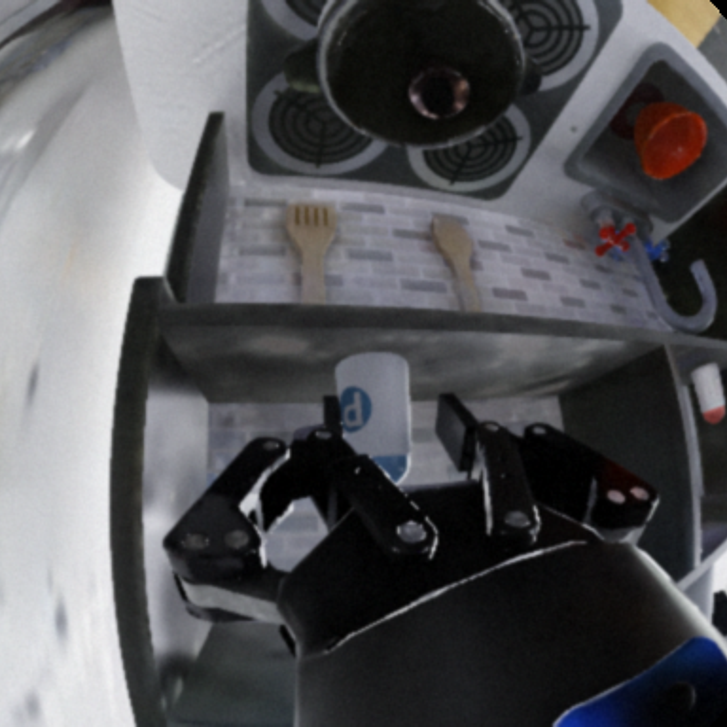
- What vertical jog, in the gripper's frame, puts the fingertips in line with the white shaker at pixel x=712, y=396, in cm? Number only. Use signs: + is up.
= -2.2
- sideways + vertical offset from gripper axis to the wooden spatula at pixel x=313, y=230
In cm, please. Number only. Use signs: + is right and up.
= [-3.6, 9.4]
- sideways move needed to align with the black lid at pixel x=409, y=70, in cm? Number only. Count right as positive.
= 1.5
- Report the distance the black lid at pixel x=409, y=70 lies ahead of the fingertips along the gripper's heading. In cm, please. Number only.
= 2.3
